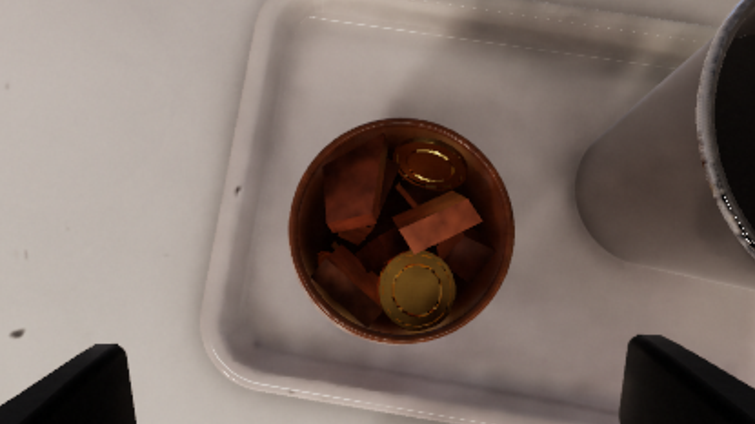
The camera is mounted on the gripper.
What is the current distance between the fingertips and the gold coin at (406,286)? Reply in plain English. That's about 2.7 inches.
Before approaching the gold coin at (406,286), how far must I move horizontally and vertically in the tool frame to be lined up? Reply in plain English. Move 0.4 inches to the right and 0.5 inches down.
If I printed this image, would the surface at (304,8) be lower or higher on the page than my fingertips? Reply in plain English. In the image, the surface at (304,8) appears higher than the fingertips.
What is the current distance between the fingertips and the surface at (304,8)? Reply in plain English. That's about 7.2 inches.
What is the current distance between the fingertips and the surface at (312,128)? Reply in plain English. That's about 6.1 inches.
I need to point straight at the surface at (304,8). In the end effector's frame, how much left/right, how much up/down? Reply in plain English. The in-plane displacement from the gripper axis to the surface at (304,8) amounts to 1.1 inches to the left and 2.7 inches up.
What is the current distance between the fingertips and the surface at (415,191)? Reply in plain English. That's about 3.8 inches.
